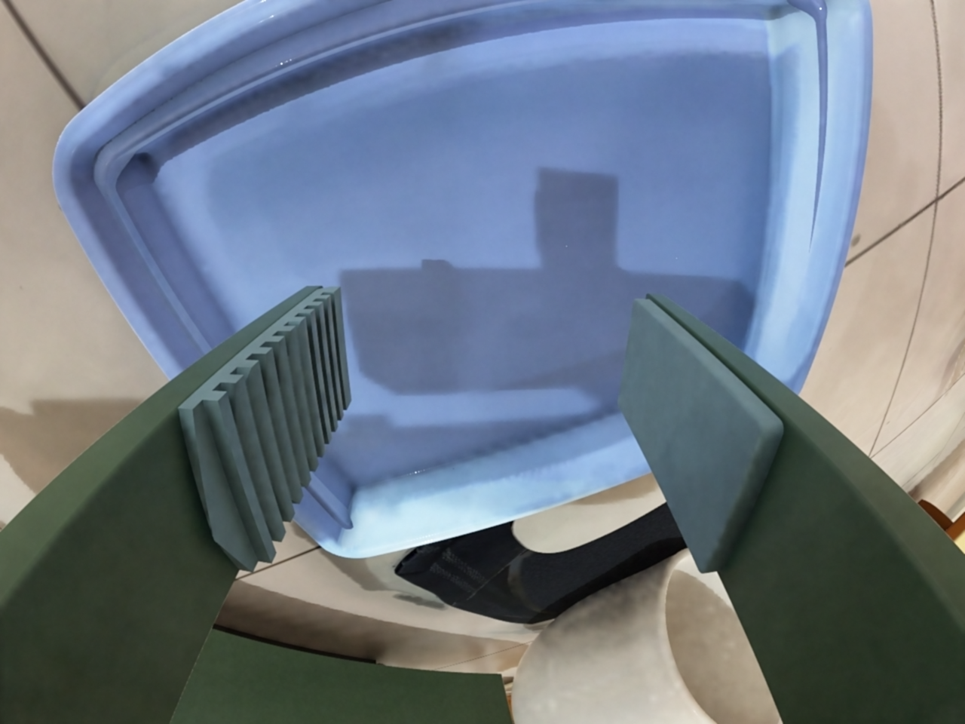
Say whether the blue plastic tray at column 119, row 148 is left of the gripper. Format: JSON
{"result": true}
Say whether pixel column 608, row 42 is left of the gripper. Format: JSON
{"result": false}
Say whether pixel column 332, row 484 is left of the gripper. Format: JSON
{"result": true}
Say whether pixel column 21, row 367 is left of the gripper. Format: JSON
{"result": true}
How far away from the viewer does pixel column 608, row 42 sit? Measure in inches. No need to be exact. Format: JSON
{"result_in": 4}
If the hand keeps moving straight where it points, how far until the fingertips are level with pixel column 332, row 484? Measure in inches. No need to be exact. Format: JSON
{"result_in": 3}
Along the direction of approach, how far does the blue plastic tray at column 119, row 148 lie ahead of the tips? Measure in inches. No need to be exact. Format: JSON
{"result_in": 1}
